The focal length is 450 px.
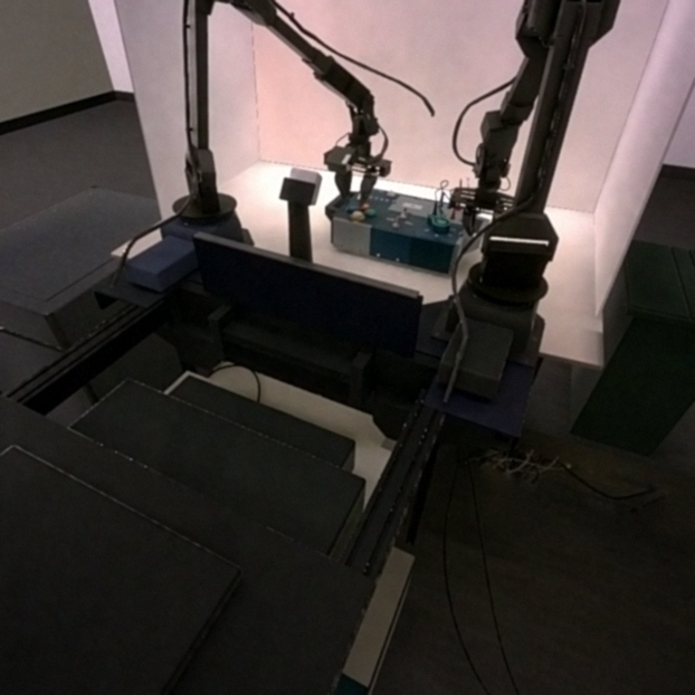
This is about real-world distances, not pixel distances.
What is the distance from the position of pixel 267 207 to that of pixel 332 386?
30.64 inches

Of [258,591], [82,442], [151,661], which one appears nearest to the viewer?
[151,661]

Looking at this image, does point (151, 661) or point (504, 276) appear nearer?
point (151, 661)

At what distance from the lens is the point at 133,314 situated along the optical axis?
74.5 cm

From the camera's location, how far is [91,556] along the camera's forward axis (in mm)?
422

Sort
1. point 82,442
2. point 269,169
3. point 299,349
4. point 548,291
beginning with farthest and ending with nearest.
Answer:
point 269,169 > point 548,291 > point 299,349 > point 82,442

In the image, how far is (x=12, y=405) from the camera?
58.0cm

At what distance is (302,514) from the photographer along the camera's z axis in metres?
0.546

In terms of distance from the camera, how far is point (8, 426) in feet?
1.819

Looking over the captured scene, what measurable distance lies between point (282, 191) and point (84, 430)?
17.21 inches

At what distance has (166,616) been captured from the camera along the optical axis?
0.385 m

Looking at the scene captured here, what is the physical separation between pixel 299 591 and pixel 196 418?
0.321 meters

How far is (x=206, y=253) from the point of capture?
2.450 feet

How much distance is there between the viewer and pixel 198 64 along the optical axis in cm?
72.2

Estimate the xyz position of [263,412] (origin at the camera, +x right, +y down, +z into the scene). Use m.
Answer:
(-0.134, 0.103, 0.712)

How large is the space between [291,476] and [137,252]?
0.804 m

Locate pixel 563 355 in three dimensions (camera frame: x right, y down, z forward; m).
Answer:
(0.412, 0.015, 0.853)

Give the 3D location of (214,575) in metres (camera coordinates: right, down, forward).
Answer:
(-0.123, 0.210, 0.411)

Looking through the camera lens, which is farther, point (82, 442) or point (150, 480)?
point (82, 442)

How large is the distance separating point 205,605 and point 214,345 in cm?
49.9

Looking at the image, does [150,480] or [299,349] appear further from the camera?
[299,349]

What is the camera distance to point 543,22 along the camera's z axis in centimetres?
53.7

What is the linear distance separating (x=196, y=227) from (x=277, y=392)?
1.140 ft
